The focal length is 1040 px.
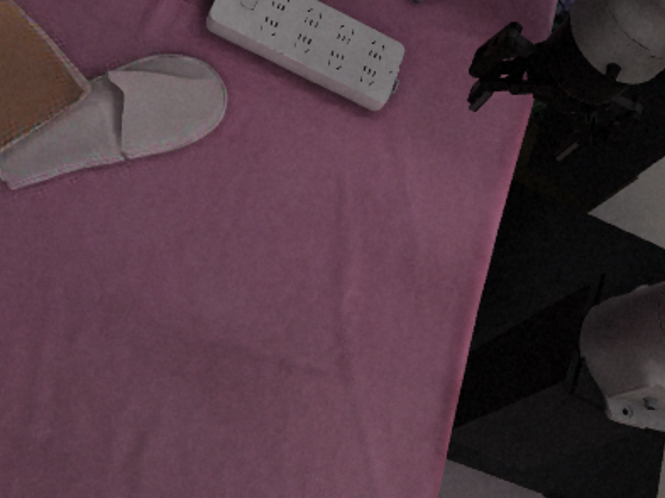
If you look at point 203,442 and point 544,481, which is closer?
point 203,442

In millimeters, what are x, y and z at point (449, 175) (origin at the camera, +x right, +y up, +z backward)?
(144, 90, -1281)

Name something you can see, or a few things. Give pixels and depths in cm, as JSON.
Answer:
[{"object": "white slipper", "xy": [114, 127], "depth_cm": 115.4}, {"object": "white power strip", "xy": [251, 21], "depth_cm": 122.8}]

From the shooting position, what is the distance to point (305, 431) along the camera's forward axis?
1110mm

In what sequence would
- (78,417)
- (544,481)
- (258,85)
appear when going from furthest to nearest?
(544,481)
(258,85)
(78,417)

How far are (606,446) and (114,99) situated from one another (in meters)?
1.150

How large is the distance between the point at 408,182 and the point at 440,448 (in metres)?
0.322

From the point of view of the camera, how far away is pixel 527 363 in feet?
4.511

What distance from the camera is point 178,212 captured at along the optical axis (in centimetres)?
114.9

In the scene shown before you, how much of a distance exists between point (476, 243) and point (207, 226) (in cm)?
32.9

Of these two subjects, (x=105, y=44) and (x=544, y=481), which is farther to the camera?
(x=544, y=481)

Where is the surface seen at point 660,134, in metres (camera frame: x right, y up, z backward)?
(0.501, 0.175, -1.578)

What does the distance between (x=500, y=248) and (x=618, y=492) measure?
0.496m

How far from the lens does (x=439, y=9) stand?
1363 mm

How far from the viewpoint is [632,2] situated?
2.441 ft

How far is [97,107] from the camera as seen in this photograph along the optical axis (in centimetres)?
115.6

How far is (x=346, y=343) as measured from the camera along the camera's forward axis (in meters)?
1.160

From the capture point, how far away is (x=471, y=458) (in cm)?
177.7
